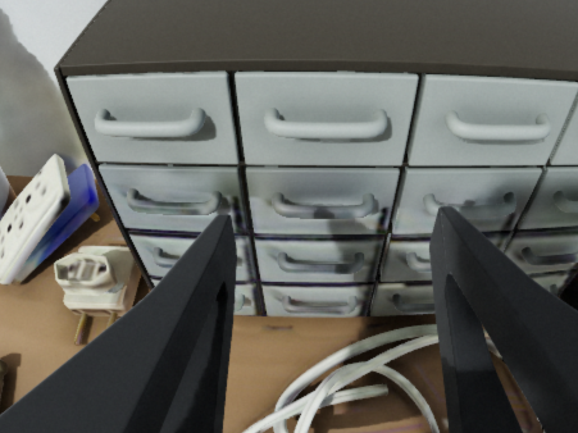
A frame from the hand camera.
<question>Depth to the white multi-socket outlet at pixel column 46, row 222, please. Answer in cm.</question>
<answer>23.5 cm</answer>
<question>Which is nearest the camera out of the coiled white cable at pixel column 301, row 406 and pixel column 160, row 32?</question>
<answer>Pixel column 160, row 32</answer>
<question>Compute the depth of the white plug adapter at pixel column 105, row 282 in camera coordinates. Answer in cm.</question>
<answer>22.0 cm</answer>
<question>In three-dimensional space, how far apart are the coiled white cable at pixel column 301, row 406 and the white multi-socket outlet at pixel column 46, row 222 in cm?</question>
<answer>16.7 cm</answer>
